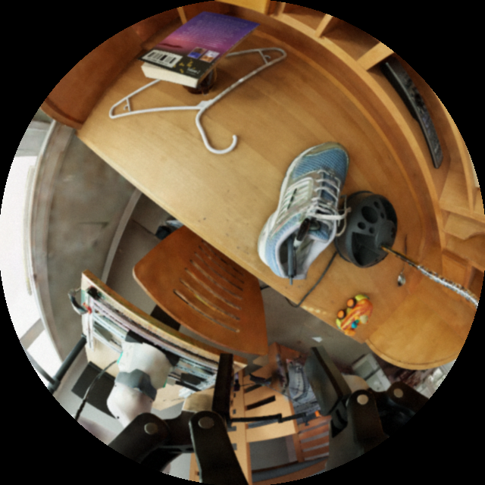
Q: Ignoring left-right and up-down, how far ahead of the fingers along the gripper's axis is the blue grey sneaker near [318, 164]? [m] Just the number.
A: 0.18
Q: From the fingertips, how far forward (along the gripper axis) is pixel [179, 149]? [m] Just the number.
A: 0.22
Q: Sideways distance, fingertips to the wooden chair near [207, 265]? [m]
A: left: 0.12
Q: Lateral shift needed to align the end effector with the blue grey sneaker? [m]
A: right: 0.11
Q: The purple paperback book near [195, 63]: how far above or below the gripper axis, as the wrist camera sees it? [m]
A: up: 0.29
Q: I need the approach-axis distance from the fingertips to the orange toy car. [m] Just the number.
A: 0.25
